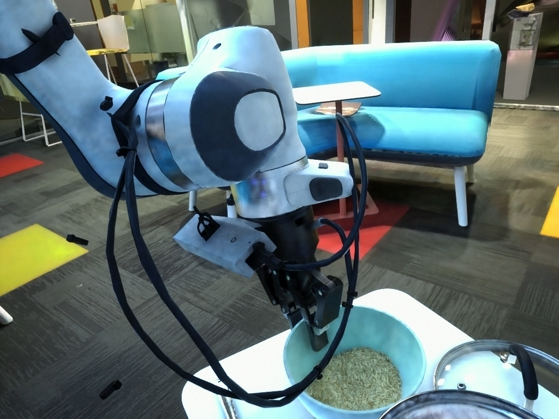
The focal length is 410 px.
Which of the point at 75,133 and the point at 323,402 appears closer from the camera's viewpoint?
the point at 75,133

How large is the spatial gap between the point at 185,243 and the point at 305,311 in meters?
0.152

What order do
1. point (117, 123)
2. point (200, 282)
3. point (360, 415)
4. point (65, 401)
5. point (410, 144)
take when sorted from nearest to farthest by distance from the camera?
point (117, 123) < point (360, 415) < point (65, 401) < point (200, 282) < point (410, 144)

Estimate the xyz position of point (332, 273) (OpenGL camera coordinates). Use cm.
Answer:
(22.7, -27.1, -174.7)

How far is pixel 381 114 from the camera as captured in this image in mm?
2241

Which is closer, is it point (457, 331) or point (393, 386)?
point (393, 386)

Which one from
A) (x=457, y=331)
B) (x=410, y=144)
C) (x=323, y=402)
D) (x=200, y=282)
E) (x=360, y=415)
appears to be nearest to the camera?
(x=360, y=415)

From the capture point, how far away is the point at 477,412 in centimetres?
35.3

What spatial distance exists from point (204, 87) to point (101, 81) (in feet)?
0.376

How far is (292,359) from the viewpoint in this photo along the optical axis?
46.7cm

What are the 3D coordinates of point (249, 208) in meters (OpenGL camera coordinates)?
(-0.030, 0.001, -0.411)

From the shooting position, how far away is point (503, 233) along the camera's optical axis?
191.4 centimetres

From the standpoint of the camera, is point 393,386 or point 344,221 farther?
point 344,221

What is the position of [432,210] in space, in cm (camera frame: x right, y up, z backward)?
(81.2, -0.4, -217.2)

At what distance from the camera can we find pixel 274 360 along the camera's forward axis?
1.760 feet

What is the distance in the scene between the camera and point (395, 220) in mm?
2109

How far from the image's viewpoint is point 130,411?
1216mm

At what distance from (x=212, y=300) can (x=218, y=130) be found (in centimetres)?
143.7

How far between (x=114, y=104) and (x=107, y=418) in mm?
1167

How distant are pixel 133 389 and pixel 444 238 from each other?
145.1 cm

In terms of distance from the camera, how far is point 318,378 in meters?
0.344

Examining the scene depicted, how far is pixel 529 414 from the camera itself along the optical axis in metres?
0.332

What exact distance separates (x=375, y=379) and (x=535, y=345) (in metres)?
1.123
